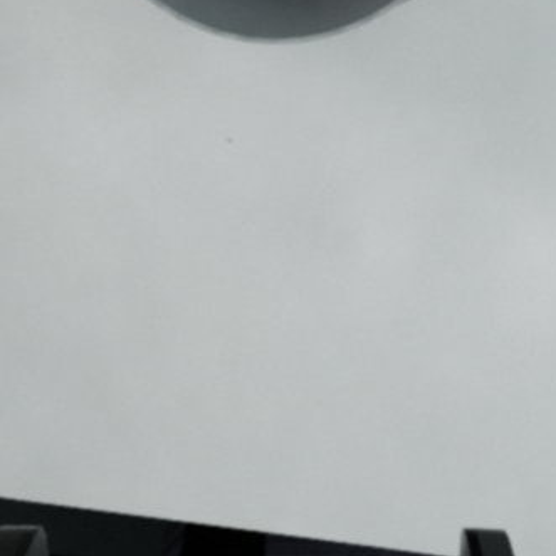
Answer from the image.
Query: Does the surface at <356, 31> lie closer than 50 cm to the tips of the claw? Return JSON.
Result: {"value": true}
